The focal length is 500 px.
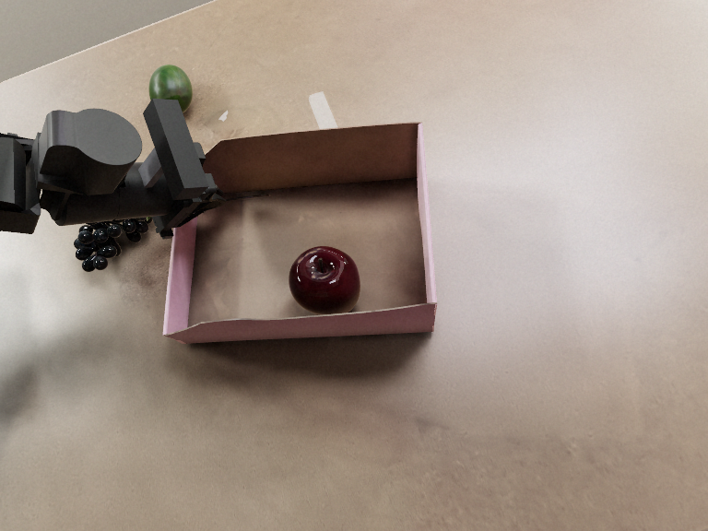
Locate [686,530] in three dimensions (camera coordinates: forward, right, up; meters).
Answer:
(0.488, 0.324, -0.258)

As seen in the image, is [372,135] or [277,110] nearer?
[372,135]

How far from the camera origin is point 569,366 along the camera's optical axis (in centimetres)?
55.3

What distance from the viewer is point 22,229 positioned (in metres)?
0.444

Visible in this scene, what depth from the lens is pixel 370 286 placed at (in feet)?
2.005

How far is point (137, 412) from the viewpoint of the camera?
0.596 meters

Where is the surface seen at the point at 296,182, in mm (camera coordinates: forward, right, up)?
(660, -76, 109)

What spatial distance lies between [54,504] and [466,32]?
80.7cm

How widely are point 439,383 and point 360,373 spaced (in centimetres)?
9.0

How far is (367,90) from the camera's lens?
71.5 centimetres

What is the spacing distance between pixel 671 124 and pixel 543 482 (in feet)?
1.539

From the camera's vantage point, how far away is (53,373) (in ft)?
2.057

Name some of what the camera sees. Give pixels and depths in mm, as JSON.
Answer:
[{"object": "dark red apple", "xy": [336, 289], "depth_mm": 531}]

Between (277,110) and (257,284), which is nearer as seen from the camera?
(257,284)

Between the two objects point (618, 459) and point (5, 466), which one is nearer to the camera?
point (618, 459)

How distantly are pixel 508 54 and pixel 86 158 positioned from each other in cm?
56.8

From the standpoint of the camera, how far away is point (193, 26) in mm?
800

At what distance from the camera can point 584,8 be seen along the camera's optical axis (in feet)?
2.349
